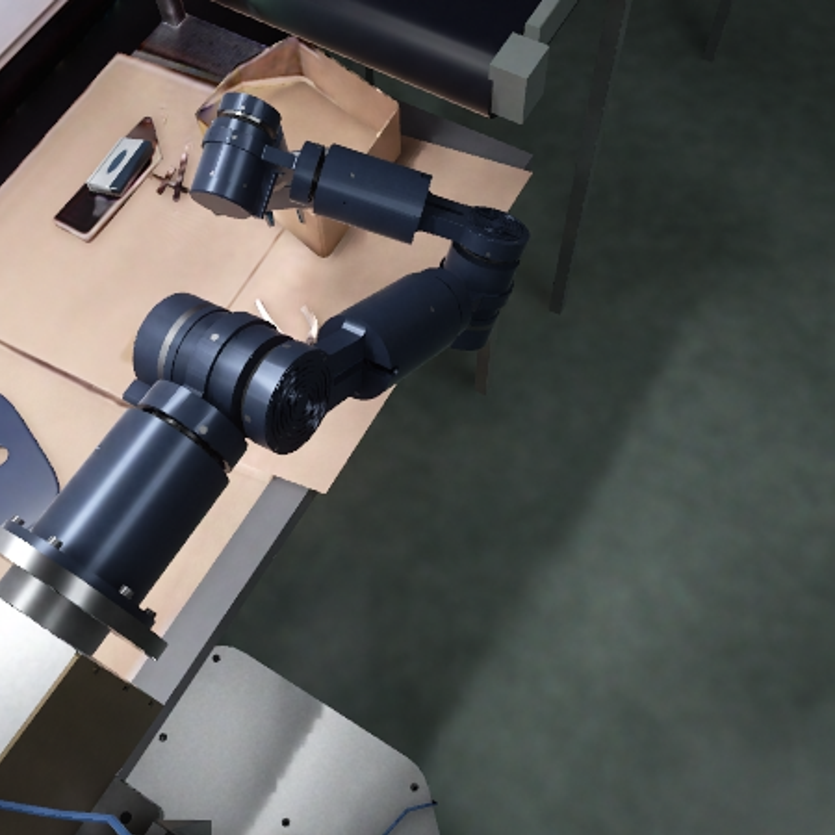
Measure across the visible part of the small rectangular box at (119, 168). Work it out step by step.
Actual span ≈ 10.8 cm
Opposite edges: (101, 192), (141, 139)
Span in the image = √((141 − 101)² + (192 − 139)²) = 66 px
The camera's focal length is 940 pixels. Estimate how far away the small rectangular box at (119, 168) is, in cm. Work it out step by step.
Depth = focal length × actual span ÷ span in the image = 940 × 10.8 ÷ 66 = 153.8 cm
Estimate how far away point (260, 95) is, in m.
1.498
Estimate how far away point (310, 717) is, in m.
1.425
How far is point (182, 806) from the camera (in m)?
1.381
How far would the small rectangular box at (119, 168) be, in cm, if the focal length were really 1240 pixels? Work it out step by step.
Depth = focal length × actual span ÷ span in the image = 1240 × 10.8 ÷ 66 = 202.9 cm
